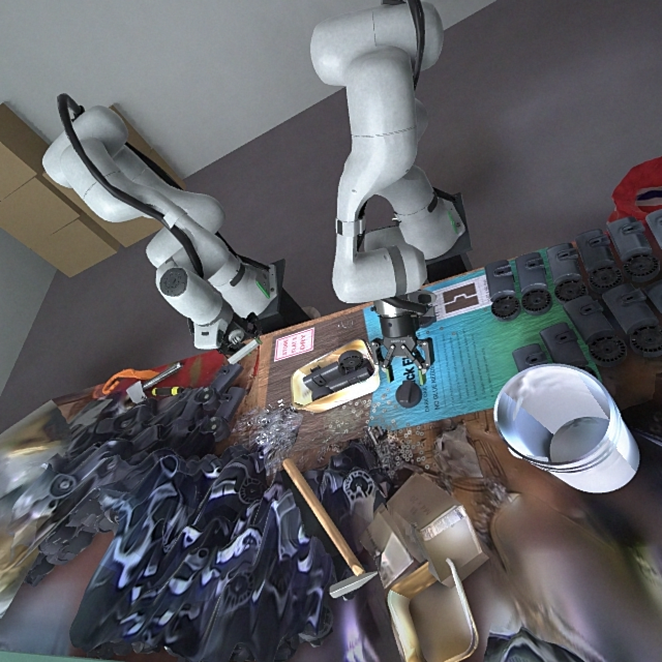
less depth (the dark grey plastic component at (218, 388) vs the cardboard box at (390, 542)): cardboard box
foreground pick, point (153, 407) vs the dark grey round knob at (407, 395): dark grey round knob at (407, 395)
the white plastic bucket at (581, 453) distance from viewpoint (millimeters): 882
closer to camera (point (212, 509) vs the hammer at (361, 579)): hammer at (361, 579)
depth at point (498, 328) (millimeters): 1114
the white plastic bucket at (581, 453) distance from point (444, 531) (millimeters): 293
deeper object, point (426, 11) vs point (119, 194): point (119, 194)
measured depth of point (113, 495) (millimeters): 1184
